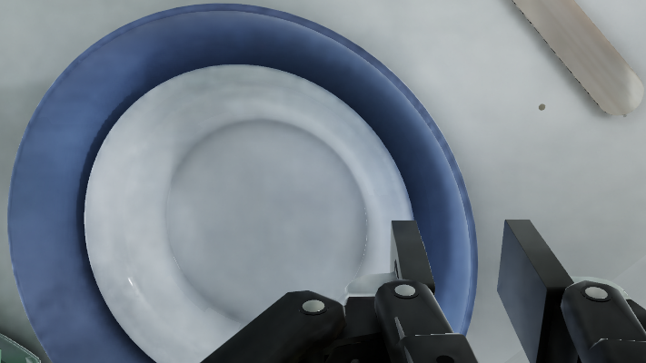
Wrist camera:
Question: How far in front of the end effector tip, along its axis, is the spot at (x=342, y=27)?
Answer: around 11.1 centimetres

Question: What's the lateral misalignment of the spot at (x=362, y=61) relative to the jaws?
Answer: left by 2.5 centimetres

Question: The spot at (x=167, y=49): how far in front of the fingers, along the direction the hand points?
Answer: around 8.5 centimetres

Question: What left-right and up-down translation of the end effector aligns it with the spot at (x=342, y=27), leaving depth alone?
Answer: left by 3.2 centimetres, up by 4.9 centimetres

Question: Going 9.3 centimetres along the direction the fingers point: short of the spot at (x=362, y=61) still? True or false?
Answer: false

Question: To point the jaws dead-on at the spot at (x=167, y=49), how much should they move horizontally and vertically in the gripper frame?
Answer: left by 9.7 centimetres, up by 4.4 centimetres

